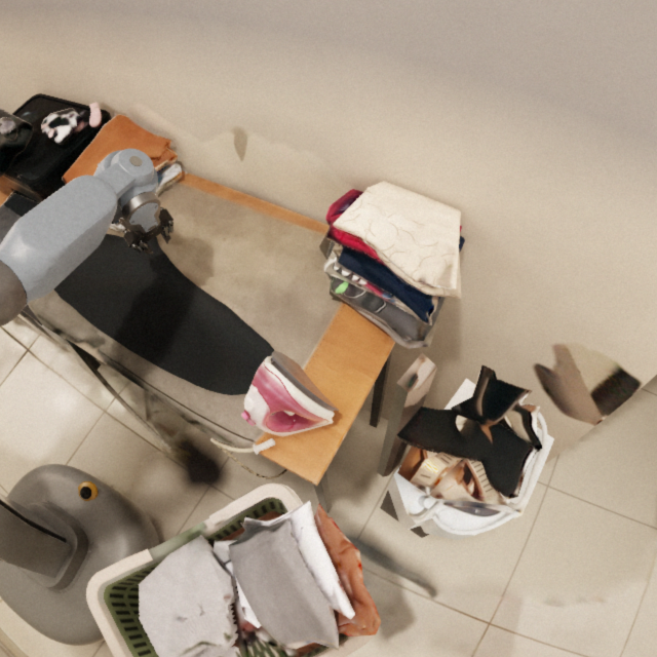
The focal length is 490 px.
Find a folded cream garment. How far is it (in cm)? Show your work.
Position in the image: (430, 226)
Edge pixels: (342, 212), (459, 258)
Apparent size = sqrt((459 - 342)^2 + (258 - 212)^2) = 126 px
Actual size ≈ 19.8 cm
Distance from the camera = focal length * actual size / apparent size = 490 * 19.8 / 126 = 77.0 cm
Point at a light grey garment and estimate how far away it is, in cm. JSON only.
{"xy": [189, 624], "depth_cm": 57.6}
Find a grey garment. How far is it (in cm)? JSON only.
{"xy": [259, 553], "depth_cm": 61.6}
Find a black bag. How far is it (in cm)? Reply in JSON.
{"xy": [1, 155], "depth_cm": 98.0}
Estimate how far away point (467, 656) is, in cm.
117.4
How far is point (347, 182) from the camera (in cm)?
87.6
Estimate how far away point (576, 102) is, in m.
0.528
